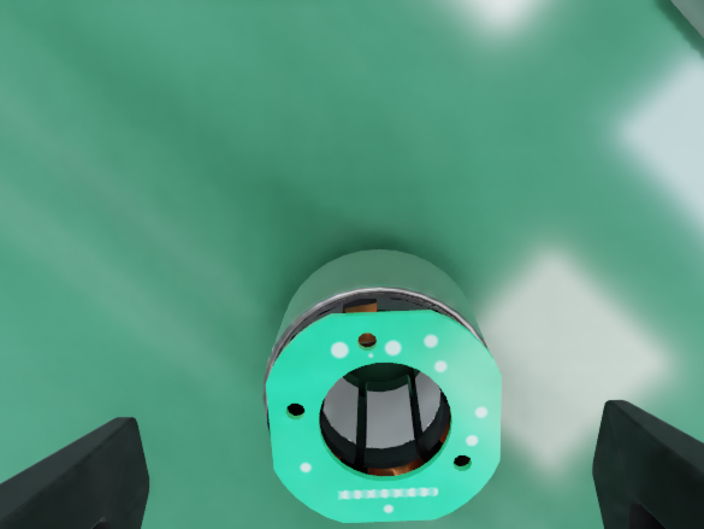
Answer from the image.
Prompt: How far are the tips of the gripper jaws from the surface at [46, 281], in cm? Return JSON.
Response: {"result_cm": 9.6}

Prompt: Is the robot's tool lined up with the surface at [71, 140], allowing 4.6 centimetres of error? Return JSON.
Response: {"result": false}

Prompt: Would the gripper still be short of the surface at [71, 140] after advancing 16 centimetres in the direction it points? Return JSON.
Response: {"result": false}

